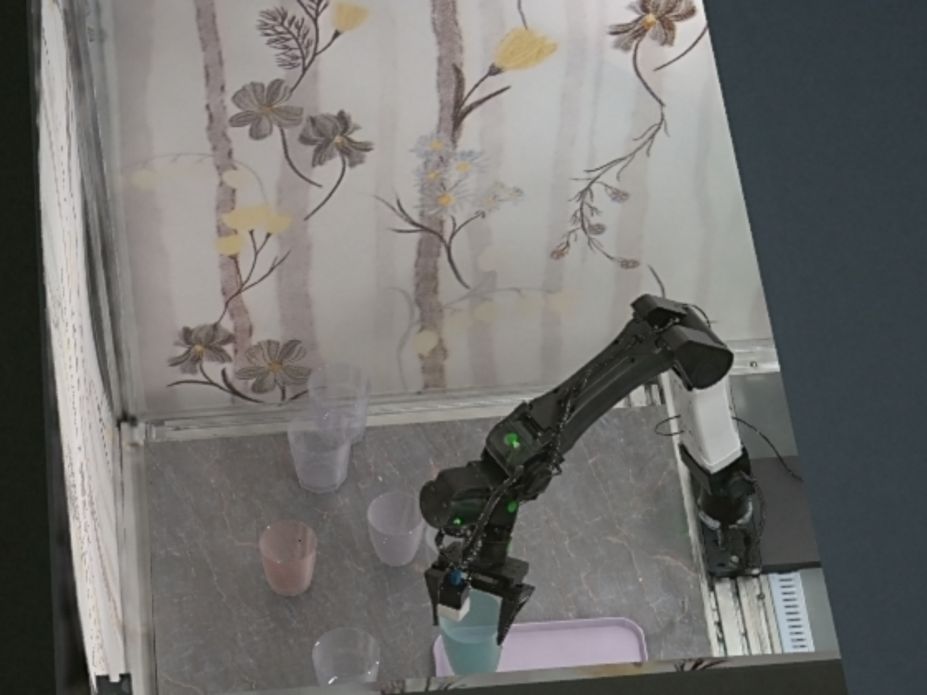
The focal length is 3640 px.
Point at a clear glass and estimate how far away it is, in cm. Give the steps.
Location: (319, 446)
Edge pixels: (319, 408), (319, 493)
Span in the image = 493 - 408 = 85 px
Real span ≈ 11.3 cm
Depth = focal length · real span / span in the image = 3640 · 11.3 / 85 = 483.9 cm
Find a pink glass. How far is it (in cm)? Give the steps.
Location: (294, 538)
Edge pixels: (288, 520), (288, 595)
Span in the image = 595 - 520 = 75 px
Real span ≈ 9.8 cm
Depth = focal length · real span / span in the image = 3640 · 9.8 / 75 = 475.6 cm
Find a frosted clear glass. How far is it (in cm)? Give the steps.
Location: (405, 532)
Edge pixels: (395, 491), (395, 566)
Span in the image = 566 - 491 = 75 px
Real span ≈ 9.6 cm
Depth = focal length · real span / span in the image = 3640 · 9.6 / 75 = 465.9 cm
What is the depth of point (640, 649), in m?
4.635
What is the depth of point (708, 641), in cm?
465.1
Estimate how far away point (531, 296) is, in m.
4.861
